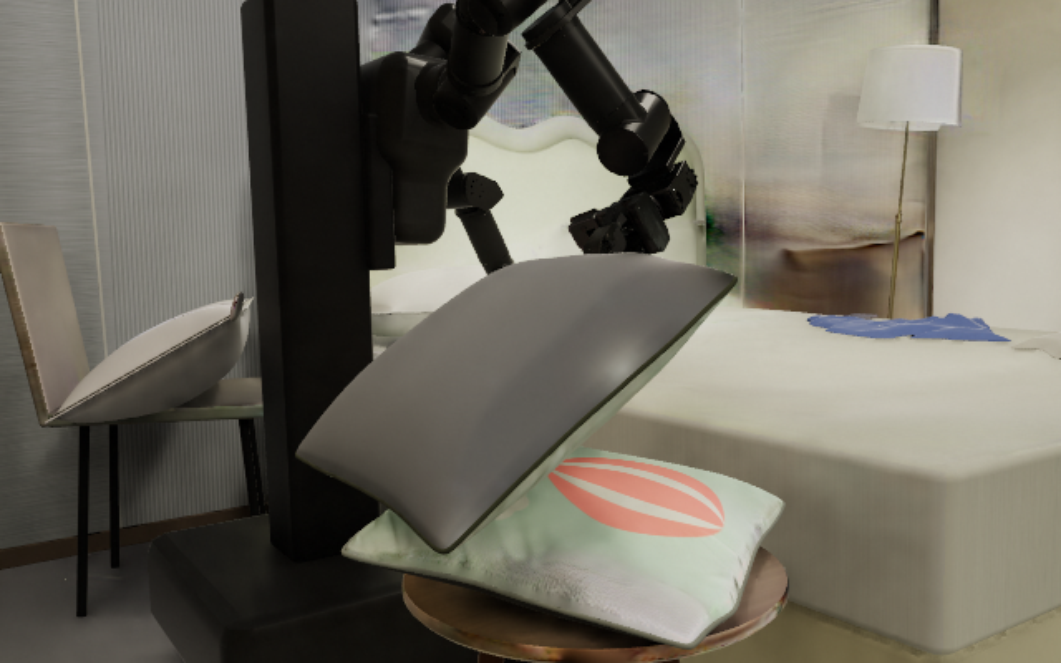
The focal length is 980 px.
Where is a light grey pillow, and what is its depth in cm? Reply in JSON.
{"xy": [198, 358], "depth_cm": 199.4}
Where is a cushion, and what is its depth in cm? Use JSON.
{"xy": [504, 390], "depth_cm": 96.0}
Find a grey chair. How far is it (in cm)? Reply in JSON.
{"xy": [47, 330], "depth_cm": 218.4}
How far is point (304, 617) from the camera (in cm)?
147.0
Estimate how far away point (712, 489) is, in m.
1.17
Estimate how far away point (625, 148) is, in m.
1.33
